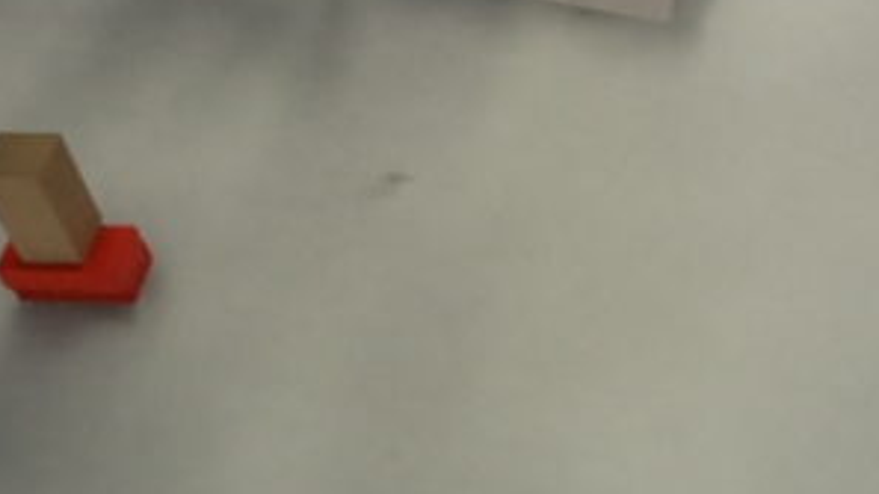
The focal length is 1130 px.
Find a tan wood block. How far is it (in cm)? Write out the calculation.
Pixel: (25, 184)
Edge pixels: (6, 133), (70, 262)
Size in the image = √((70 − 6)² + (262 − 133)²) = 144 px
True size ≈ 5.8 cm
Depth = focal length × true size ÷ size in the image = 1130 × 5.8 ÷ 144 = 45.5 cm
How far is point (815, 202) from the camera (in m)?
0.518
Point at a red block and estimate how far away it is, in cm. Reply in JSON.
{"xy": [102, 276], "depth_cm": 46.1}
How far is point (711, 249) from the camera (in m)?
0.500
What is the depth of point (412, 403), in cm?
44.7
